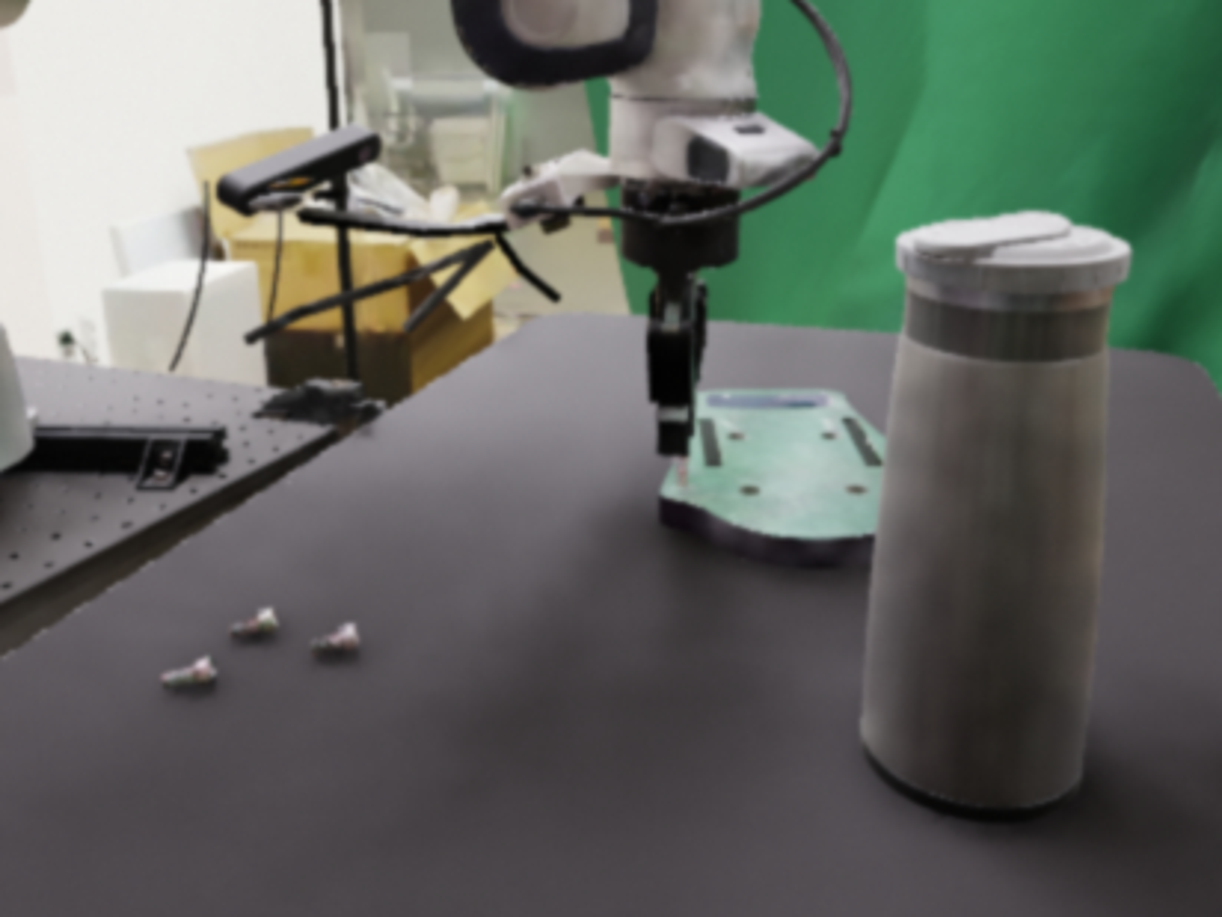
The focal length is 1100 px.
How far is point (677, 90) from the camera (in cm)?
62.3
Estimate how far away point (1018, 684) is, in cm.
43.2
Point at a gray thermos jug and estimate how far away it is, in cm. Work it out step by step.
Pixel: (1006, 413)
Endpoints: (875, 541), (1099, 558)
Span in pixels = √((1099 - 875)² + (558 - 541)²) = 225 px
Actual span ≈ 8.7 cm
Distance from the camera = focal length · actual span / span in pixels = 1100 · 8.7 / 225 = 42.5 cm
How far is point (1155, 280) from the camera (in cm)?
107.1
